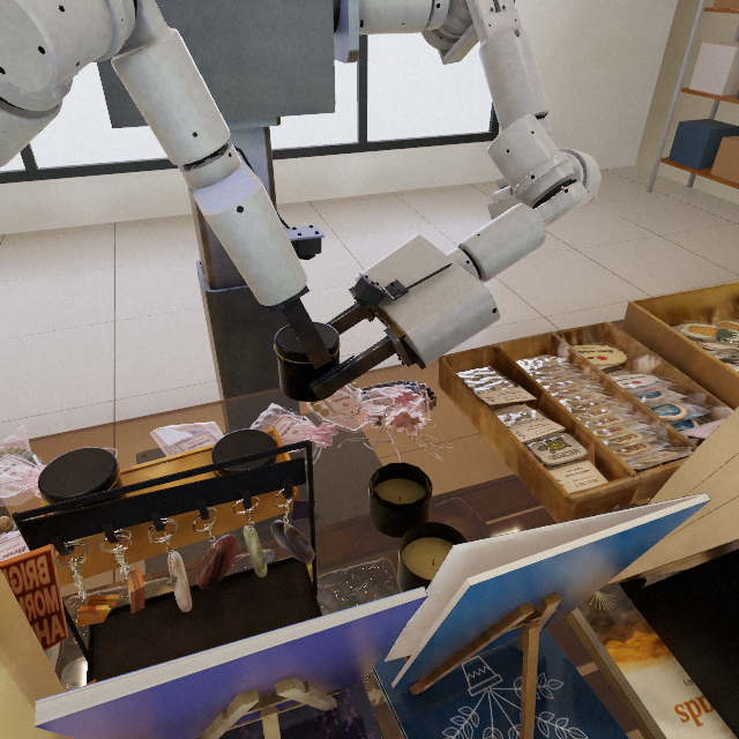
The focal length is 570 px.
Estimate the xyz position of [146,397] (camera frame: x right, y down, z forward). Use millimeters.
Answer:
(-829, 105, 2126)

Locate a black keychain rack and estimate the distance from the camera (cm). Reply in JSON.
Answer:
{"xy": [240, 599], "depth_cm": 51.4}

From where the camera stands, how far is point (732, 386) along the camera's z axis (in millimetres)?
681

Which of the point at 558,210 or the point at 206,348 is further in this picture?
the point at 206,348

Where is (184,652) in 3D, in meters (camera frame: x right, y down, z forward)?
(-0.153, 0.234, 0.474)

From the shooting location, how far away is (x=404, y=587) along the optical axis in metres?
0.514

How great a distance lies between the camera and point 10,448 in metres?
0.654

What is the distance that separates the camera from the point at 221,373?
1017 mm

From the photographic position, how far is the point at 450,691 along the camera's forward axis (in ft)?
1.452

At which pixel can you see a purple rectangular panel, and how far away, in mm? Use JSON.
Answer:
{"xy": [184, 710], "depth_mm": 275}

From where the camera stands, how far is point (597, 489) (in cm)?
56.8

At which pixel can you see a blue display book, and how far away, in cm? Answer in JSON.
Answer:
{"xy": [489, 584], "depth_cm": 26.6}

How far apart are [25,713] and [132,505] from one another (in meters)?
0.138

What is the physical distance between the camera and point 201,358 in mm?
2343

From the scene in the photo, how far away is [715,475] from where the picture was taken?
1.097ft

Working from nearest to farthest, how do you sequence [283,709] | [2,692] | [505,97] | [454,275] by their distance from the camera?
[2,692] → [283,709] → [454,275] → [505,97]

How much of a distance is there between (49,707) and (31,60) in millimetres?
325

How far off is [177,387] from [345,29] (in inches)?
64.75

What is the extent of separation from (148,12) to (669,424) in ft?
2.131

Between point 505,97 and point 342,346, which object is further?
point 342,346
